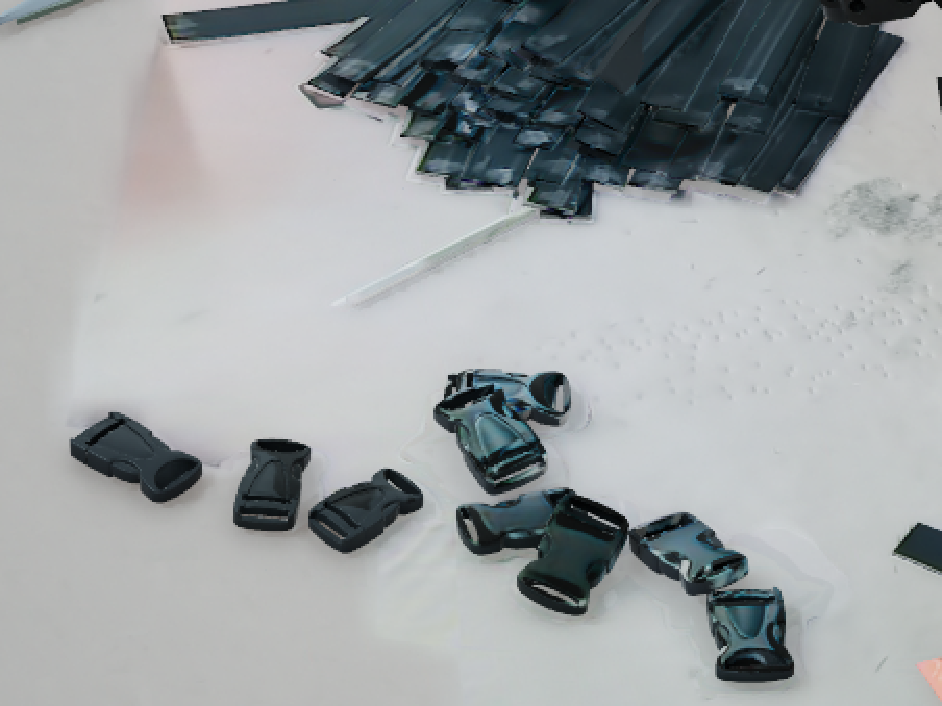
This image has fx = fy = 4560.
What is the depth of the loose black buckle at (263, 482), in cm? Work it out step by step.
Real span ~ 2.3 cm
Opposite edges: (241, 478), (301, 491)
Span in pixels = sqrt((301 - 241)**2 + (491 - 478)**2) = 61 px
Depth = focal length * real span / span in pixels = 4560 * 2.3 / 61 = 171.9 cm
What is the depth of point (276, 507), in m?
1.676
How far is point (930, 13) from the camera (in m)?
1.967
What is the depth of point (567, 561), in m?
1.653
